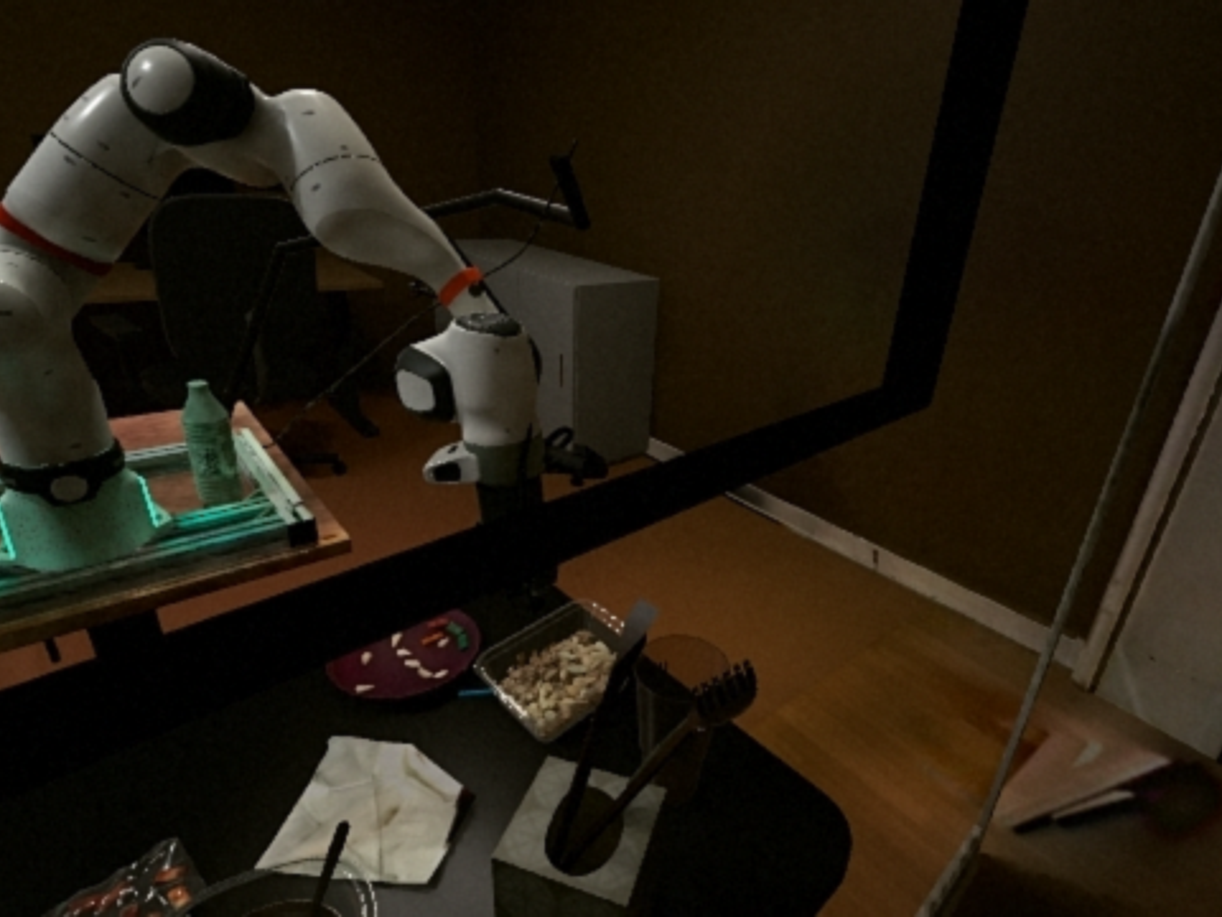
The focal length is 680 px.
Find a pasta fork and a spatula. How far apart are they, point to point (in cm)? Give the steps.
Pasta fork: pixel (711, 709), depth ≈ 56.1 cm
Spatula: pixel (640, 610), depth ≈ 56.5 cm
Difference in the image plane ≈ 10.1 cm
Depth difference = 56.5 - 56.1 = 0.4 cm
Total distance = √(difference in the image plane² + depth difference²) = √(10.1² + 0.4²) = 10.1 cm
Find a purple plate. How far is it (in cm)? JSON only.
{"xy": [395, 671], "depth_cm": 88.6}
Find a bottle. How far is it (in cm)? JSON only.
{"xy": [225, 475], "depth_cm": 109.8}
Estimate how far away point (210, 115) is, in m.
0.711
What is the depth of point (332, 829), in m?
0.681
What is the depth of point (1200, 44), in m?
1.562
